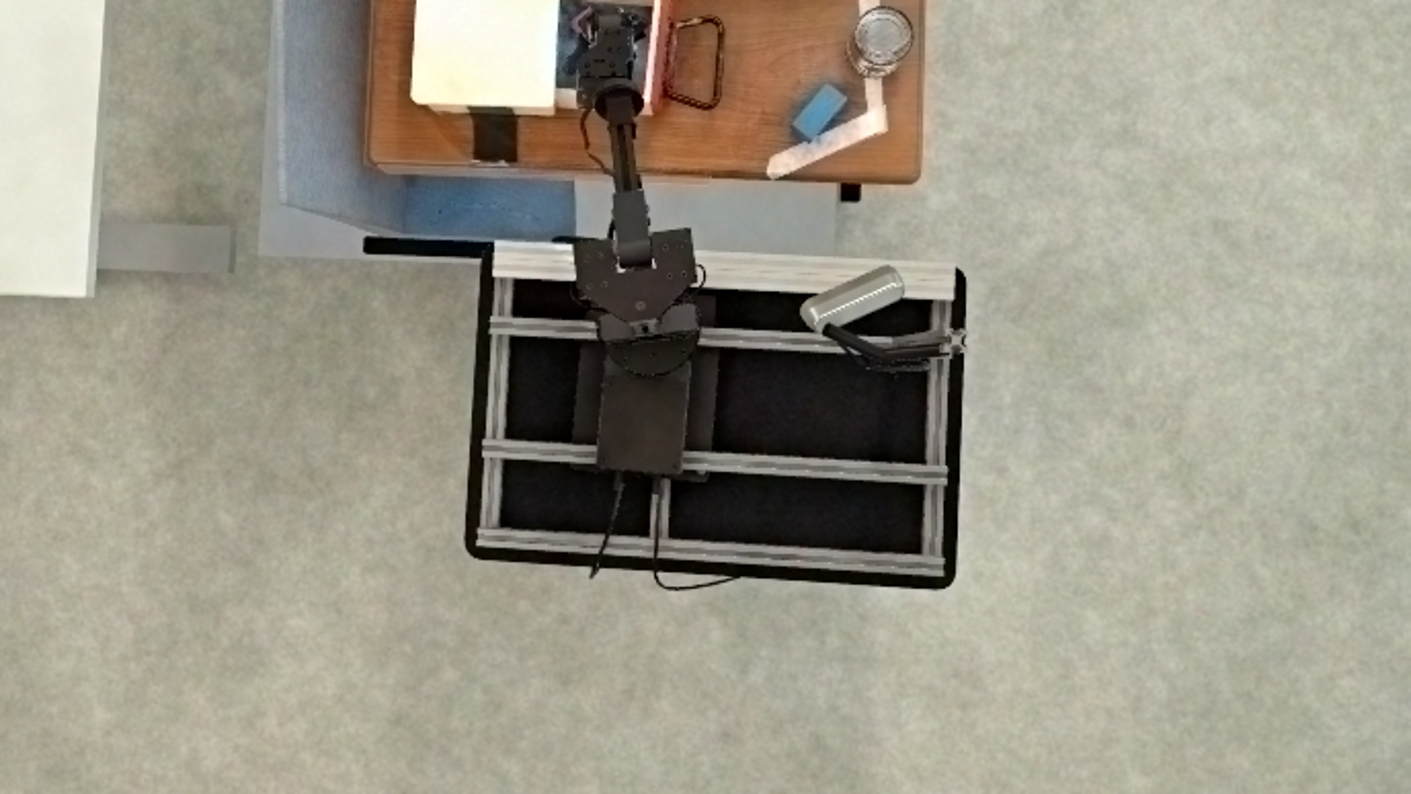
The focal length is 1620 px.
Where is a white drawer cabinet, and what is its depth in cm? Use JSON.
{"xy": [480, 7], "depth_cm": 167.3}
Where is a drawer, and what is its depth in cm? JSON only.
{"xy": [663, 62], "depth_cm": 167.0}
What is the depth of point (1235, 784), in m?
2.276
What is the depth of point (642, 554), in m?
1.703
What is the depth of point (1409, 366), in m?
2.304
